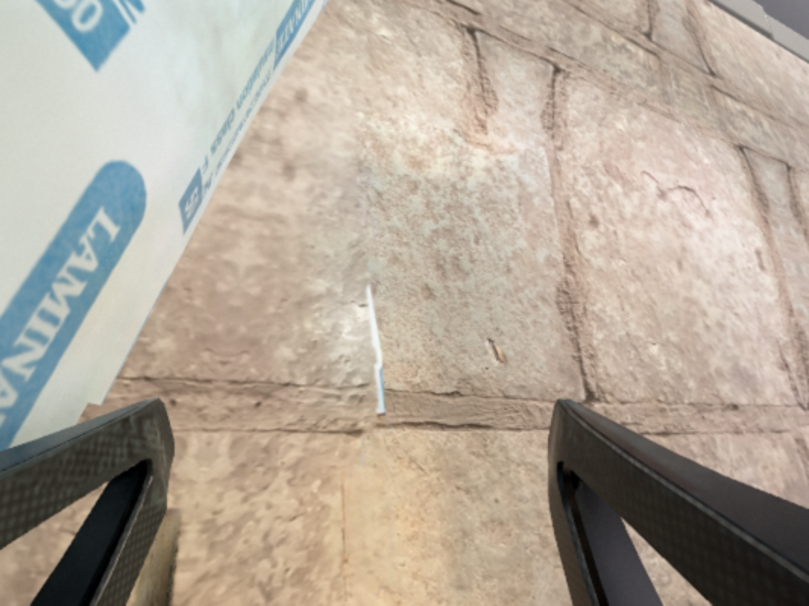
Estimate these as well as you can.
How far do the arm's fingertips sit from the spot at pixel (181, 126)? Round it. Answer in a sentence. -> The spot at pixel (181, 126) lies roughly 0.07 m from the fingertips.
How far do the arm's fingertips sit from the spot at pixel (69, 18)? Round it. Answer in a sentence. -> The spot at pixel (69, 18) lies roughly 0.08 m from the fingertips.
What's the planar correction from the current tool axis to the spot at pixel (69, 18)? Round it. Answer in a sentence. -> In gripper coordinates, pointing the fingers straight at the spot at pixel (69, 18) calls for a shift of 0.04 m left and 0.07 m up.
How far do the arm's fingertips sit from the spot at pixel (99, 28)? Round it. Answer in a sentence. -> The spot at pixel (99, 28) lies roughly 0.08 m from the fingertips.
